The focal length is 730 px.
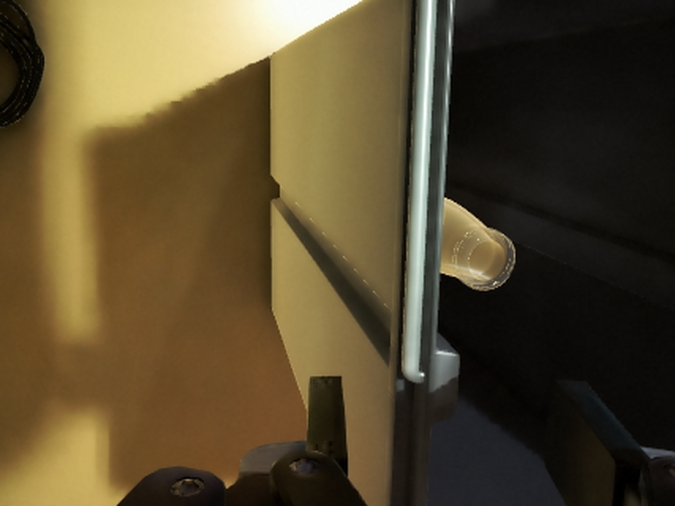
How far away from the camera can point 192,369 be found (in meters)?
0.543

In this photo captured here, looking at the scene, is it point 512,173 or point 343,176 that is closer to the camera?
point 343,176

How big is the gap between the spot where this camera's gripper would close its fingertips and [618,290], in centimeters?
18.9

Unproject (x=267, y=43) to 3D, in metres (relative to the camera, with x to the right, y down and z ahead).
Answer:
(-0.048, -0.144, 0.502)

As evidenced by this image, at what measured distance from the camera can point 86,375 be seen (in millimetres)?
525

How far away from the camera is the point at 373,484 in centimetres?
24.3

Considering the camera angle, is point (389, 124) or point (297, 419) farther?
point (297, 419)

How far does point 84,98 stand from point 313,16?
0.540 feet

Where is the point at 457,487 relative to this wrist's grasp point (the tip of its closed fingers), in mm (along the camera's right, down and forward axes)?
(30, 68, 160)

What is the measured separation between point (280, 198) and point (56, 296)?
0.171 meters

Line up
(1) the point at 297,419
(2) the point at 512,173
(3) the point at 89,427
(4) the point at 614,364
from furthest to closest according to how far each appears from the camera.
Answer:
1. (1) the point at 297,419
2. (3) the point at 89,427
3. (2) the point at 512,173
4. (4) the point at 614,364

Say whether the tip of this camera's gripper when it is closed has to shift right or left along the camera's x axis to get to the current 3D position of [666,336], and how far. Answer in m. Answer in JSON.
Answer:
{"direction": "right", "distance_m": 0.109}

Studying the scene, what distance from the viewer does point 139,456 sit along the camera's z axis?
549 mm

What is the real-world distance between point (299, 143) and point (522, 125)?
12.2cm

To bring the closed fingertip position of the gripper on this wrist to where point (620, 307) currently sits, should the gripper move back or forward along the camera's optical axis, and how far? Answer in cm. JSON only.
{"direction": "forward", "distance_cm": 15.9}

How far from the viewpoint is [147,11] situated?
480 mm

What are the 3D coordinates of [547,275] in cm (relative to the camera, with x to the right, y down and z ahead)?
(10.9, 1.2, 38.3)

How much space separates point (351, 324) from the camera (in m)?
0.271

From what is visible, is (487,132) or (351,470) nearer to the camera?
(351,470)

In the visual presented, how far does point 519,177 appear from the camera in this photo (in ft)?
1.335

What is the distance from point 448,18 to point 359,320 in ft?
0.410

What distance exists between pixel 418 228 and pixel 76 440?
1.438ft

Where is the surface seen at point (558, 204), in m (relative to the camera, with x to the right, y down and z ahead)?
(0.111, -0.024, 0.370)

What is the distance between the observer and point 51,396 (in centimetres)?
52.2

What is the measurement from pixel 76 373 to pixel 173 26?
0.830ft

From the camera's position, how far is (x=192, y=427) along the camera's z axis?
553mm

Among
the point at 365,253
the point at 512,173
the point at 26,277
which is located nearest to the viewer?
the point at 365,253
